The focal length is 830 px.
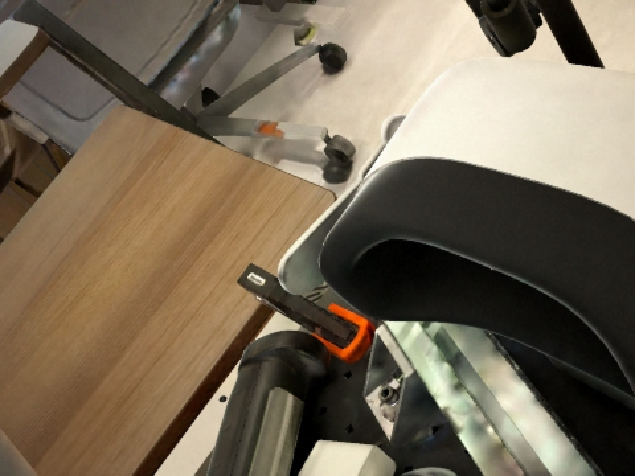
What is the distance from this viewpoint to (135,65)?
161.9 centimetres

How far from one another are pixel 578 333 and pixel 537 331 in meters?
0.018

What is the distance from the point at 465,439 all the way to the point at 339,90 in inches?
68.39

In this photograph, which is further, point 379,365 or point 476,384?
point 379,365

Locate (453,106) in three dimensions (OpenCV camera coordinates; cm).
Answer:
(5.3, -5.2, 32.6)

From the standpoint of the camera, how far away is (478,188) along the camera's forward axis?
291 mm

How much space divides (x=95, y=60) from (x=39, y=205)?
6.91 inches

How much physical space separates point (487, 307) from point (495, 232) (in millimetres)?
90

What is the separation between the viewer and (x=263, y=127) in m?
1.907

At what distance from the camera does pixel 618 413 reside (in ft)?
1.290

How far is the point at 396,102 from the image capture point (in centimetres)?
188.1

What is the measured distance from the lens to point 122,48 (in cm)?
159.3

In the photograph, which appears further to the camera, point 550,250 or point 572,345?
point 572,345

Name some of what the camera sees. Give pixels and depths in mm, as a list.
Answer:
- headset (536, 164): 280 mm
- enabling switch (283, 355): 478 mm

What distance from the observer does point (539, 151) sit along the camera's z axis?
0.282 metres

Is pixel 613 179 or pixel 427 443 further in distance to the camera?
pixel 427 443

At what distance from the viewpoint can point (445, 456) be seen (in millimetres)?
422

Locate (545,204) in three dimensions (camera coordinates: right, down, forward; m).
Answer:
(0.075, -0.011, 0.269)
